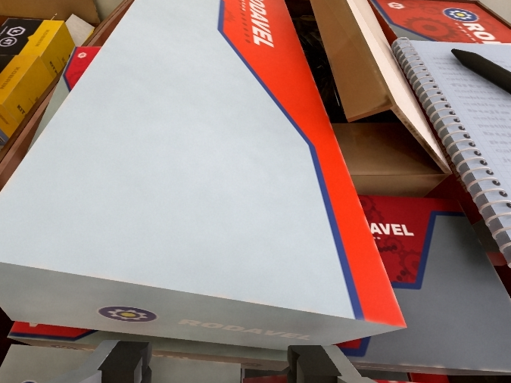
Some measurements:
How do I reposition the tool tip sideways and up or down so it's aimed at the spot at pixel (491, 186) (centimeters)? Round it. 15 cm to the right and 6 cm up should do it.
In the left-right direction, how far is the spot at pixel (320, 76) from the fingers (centimeters)? Round it. Roughly 9 cm to the right.
How far to go forward till I'm level with the spot at pixel (320, 76) (centimeters)? Round it. 16 cm.
How far in front of the tool tip does the spot at pixel (491, 186) sit along the approach axis, ignoring sideways offset (centimeters)? Round it. It's 6 cm.
